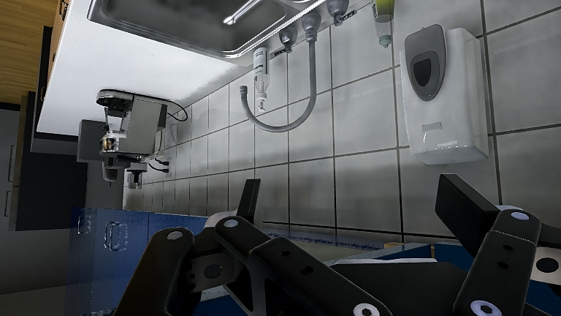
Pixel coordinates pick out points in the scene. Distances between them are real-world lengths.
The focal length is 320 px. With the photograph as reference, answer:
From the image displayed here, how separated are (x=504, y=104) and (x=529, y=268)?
648mm

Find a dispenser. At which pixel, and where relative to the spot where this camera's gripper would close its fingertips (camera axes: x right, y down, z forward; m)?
[429, 60], offset (0.250, -0.199, 0.442)

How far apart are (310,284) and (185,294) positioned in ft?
0.171

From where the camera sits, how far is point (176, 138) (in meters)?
1.899

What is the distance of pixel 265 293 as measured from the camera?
9.2 cm

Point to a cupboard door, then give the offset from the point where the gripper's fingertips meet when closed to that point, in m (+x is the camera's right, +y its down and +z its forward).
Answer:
[90, 238], offset (-1.080, 0.428, 1.608)

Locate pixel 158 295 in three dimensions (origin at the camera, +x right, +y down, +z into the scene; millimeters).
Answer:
(-31, 35, 82)

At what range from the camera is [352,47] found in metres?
0.903

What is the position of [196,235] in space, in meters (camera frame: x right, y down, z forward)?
(-0.030, 0.028, 0.116)

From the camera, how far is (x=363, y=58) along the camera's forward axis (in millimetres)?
871

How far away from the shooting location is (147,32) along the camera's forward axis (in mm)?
1016

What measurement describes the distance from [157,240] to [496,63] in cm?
72.0

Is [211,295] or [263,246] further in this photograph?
[211,295]

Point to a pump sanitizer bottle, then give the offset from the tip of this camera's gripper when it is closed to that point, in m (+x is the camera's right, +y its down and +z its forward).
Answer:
(261, 66), offset (-0.096, -0.321, 0.919)

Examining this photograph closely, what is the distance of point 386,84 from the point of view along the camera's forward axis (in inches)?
31.81

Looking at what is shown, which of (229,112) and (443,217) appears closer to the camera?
(443,217)

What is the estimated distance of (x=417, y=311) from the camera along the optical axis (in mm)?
77

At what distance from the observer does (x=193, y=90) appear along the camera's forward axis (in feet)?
5.086

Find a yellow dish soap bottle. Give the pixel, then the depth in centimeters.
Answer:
[386, 21], 76.3 centimeters

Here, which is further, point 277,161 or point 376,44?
point 277,161

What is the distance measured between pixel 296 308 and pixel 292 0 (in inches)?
36.10

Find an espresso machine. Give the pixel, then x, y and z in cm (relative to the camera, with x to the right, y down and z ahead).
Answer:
(136, 143), at (-69.6, -7.2, 155.3)

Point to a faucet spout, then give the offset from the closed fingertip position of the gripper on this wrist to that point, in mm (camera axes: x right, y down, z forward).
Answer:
(313,59), offset (59, -291, 739)
